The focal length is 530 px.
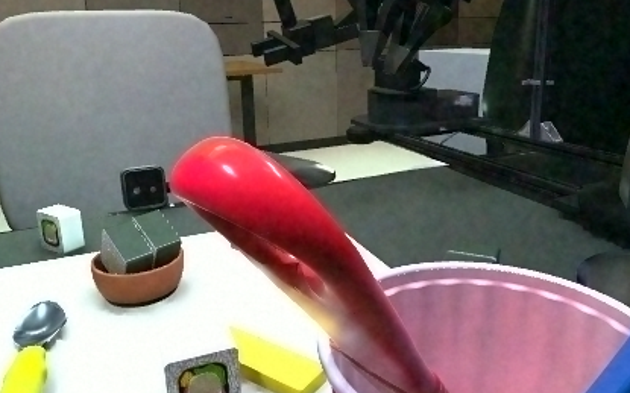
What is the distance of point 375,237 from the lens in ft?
1.70

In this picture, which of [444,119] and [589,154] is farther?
[444,119]

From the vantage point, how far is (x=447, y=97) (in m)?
0.94

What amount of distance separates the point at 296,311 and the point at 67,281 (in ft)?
0.63

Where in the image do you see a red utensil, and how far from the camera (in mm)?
(331,264), 54 mm

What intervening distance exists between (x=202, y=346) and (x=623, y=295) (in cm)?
27.4

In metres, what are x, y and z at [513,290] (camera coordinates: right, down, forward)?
(0.071, 0.033, 0.193)

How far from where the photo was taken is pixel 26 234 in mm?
549

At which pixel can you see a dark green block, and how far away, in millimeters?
(166,254), 394 millimeters

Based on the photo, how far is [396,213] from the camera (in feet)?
1.90

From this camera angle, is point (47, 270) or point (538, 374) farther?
point (47, 270)

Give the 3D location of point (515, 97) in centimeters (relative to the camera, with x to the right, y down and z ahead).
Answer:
(35.0, -17.4, 92.1)

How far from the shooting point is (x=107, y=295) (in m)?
0.39

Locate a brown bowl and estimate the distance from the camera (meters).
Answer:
[135, 284], 0.377 meters

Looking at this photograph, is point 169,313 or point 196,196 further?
point 169,313

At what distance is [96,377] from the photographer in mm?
316

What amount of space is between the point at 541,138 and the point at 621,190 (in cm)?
28.9

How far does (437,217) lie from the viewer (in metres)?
0.56

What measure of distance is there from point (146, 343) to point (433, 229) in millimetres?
296

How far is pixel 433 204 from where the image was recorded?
0.60 metres
